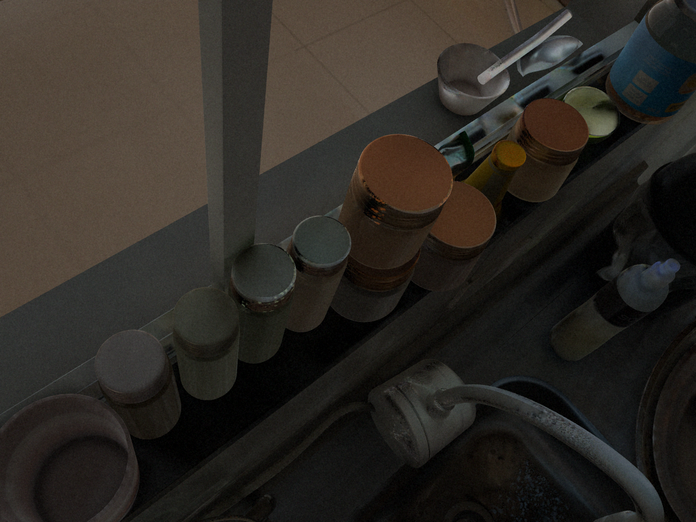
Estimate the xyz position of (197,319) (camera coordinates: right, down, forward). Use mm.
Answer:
(-90, 35, 370)

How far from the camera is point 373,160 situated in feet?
1.299

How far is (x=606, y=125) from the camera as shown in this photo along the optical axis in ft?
2.151

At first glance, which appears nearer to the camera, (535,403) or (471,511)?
(535,403)

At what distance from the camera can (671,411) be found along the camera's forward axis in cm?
89.9

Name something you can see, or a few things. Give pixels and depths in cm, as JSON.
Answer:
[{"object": "white tap", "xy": [426, 399], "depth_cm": 67.2}, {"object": "small brown jar", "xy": [135, 376], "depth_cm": 34.7}, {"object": "pale green jar", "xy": [216, 333], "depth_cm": 36.8}, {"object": "stacked jar", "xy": [404, 216], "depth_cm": 38.8}]

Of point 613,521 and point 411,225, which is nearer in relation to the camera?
point 411,225

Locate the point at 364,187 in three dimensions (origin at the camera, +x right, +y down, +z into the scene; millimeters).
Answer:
(10, -46, 388)

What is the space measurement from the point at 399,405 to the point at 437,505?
0.326 meters

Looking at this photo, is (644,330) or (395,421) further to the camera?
(644,330)

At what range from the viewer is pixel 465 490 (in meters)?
0.928

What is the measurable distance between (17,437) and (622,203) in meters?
1.000

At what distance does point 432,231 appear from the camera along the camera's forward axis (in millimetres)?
480

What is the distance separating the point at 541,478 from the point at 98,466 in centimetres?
73.1

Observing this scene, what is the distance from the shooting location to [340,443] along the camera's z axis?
2.626ft

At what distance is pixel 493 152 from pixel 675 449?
611mm

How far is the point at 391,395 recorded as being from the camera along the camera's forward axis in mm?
677

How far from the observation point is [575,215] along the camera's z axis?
98.8 cm
